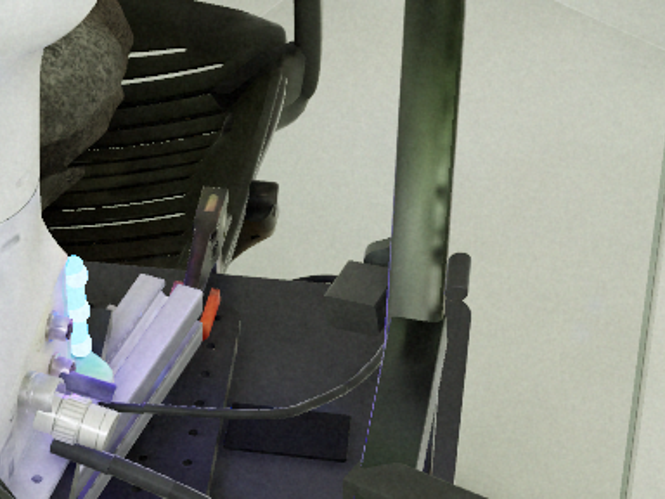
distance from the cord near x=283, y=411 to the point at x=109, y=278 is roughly 0.23 m
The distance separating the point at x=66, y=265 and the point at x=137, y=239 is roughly 0.69 m.
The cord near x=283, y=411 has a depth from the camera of 1.88 m.
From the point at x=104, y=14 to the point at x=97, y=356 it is 0.71 m.
